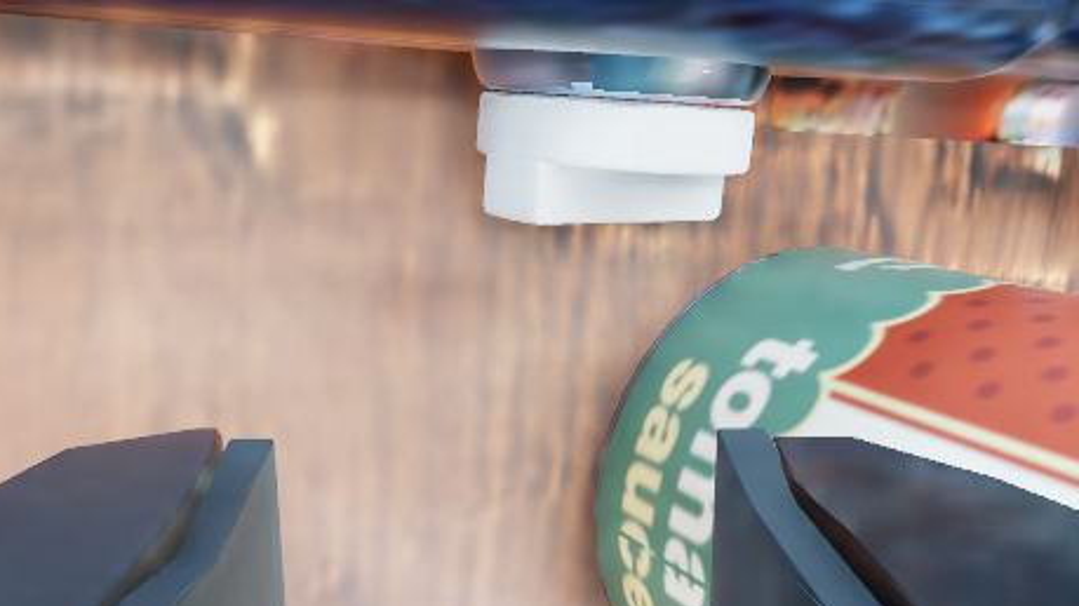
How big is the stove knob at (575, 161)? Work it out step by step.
Actual size ≈ 2.4 cm
Endpoints: (486, 155), (738, 173)
Size in the image = √((738 − 486)² + (173 − 155)²) = 253 px
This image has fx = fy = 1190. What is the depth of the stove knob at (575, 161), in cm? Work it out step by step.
Distance = focal length × actual size ÷ size in the image = 1190 × 2.4 ÷ 253 = 11.3 cm
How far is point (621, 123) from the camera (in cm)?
10.9
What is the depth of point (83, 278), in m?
0.119
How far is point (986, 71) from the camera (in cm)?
11.8
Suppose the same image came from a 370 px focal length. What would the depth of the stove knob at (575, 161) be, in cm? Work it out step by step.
Distance = focal length × actual size ÷ size in the image = 370 × 2.4 ÷ 253 = 3.5 cm
